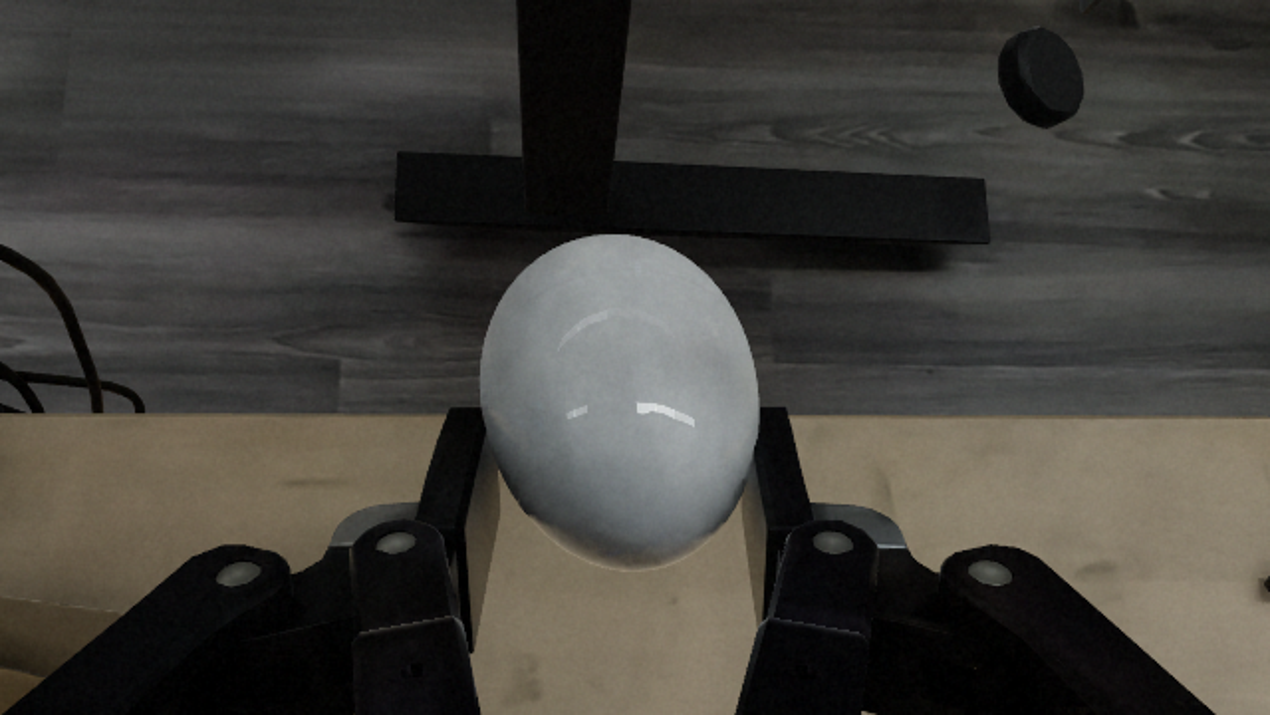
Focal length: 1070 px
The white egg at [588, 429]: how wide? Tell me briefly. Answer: 43mm
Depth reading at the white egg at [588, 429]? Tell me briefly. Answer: It's about 149mm away.
